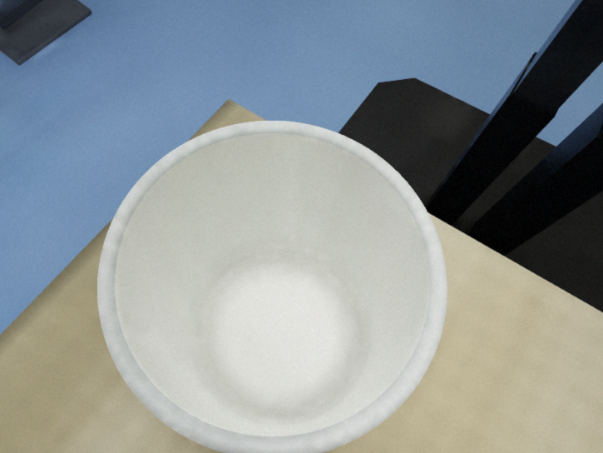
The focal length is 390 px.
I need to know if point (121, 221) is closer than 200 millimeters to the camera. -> Yes
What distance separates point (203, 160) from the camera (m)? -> 0.107 meters
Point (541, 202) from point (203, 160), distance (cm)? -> 53.4 centimeters
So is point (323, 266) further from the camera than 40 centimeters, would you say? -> No
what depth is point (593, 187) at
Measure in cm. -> 45.9 centimeters
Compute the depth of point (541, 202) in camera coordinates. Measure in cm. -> 52.1 centimeters
